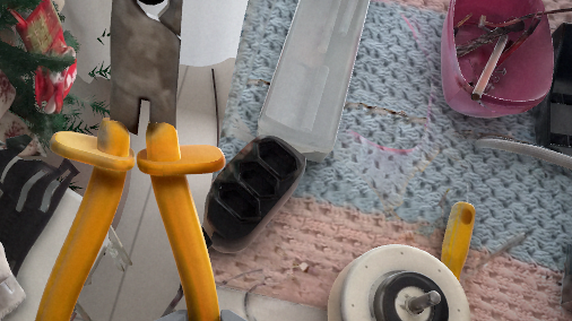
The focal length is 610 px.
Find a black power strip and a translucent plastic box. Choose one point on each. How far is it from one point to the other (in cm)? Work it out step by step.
Black power strip: at (269, 158), depth ≈ 46.1 cm
Translucent plastic box: at (299, 118), depth ≈ 46.3 cm
Offset across the image ≈ 3.8 cm
Depth offset = 46.3 − 46.1 = 0.2 cm
Total distance = √(offset across the image² + depth offset²) = √(3.8² + 0.2²) = 3.8 cm
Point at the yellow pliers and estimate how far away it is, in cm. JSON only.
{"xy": [146, 64], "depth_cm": 15.2}
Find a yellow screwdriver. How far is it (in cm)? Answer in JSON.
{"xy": [452, 253], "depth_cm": 45.2}
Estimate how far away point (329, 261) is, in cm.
46.2
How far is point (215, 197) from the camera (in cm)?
43.4
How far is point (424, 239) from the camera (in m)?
0.473
